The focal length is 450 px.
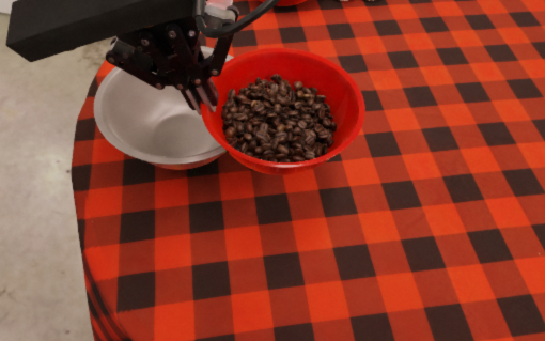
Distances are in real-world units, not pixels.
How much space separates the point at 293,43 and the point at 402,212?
332mm

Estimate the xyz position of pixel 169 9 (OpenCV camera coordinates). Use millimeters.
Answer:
(-61, -95, 263)

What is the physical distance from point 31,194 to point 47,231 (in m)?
0.157

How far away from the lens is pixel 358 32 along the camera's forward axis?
2.484 feet

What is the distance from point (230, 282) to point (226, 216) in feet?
0.273

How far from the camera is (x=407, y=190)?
1.878 feet

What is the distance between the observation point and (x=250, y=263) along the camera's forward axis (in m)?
0.495

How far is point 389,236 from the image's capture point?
1.742ft

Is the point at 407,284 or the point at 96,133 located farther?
the point at 96,133

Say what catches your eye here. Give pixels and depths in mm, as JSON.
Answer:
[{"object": "red bowl", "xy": [347, 126], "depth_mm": 463}]

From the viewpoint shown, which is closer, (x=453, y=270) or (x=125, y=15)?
(x=125, y=15)

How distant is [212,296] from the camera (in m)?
0.468

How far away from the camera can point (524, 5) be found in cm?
83.5

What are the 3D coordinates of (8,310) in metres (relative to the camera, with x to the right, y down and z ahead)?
(-0.712, 0.377, 1.144)

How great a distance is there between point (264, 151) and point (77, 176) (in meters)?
0.252

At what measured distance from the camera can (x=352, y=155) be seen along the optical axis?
0.600m

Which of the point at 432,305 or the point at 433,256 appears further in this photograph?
the point at 433,256

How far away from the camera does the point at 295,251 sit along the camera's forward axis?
509 mm
